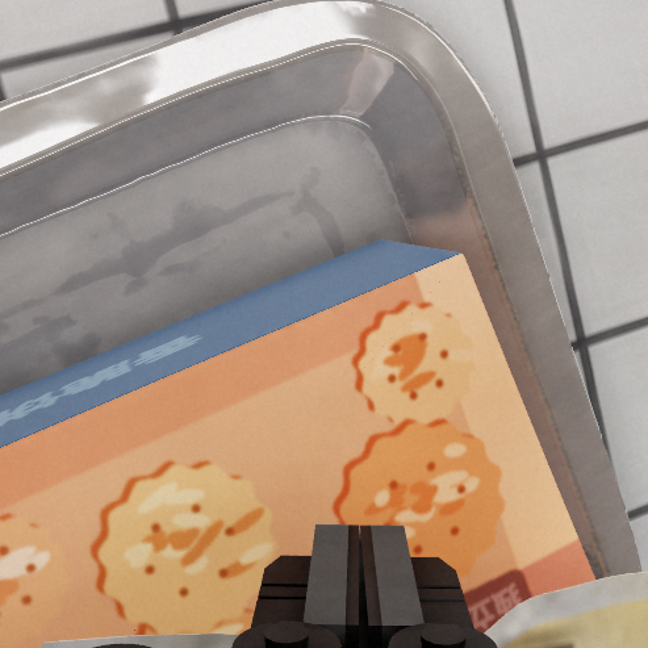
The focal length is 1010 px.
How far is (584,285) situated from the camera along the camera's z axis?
248 millimetres

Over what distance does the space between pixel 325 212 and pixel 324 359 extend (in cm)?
5.2

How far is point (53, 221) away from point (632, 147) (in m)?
0.14

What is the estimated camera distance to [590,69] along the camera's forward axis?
0.24 metres

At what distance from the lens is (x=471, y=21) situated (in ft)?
0.75

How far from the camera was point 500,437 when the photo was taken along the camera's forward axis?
0.19 m

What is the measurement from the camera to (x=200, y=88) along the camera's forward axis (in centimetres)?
19.8

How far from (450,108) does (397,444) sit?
74mm

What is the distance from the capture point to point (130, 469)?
0.569ft

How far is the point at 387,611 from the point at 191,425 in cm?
6.2

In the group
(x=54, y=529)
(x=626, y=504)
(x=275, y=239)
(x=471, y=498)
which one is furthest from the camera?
(x=626, y=504)

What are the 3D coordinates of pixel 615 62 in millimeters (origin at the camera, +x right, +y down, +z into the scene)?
(70, -63, 242)

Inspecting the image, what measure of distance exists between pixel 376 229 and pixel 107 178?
60 mm

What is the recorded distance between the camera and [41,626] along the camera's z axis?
6.79 inches

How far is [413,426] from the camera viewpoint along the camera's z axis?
188mm

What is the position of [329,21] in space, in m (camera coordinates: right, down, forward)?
(0.001, -0.061, 0.204)

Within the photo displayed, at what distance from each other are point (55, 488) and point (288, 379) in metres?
0.04

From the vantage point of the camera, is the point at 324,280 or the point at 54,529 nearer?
the point at 54,529

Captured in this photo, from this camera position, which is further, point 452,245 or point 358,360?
point 452,245

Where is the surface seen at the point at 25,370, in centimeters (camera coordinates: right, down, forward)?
(-6.1, 0.9, 20.9)

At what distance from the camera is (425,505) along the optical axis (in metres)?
0.19

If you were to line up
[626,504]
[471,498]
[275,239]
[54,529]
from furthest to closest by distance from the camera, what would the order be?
1. [626,504]
2. [275,239]
3. [471,498]
4. [54,529]
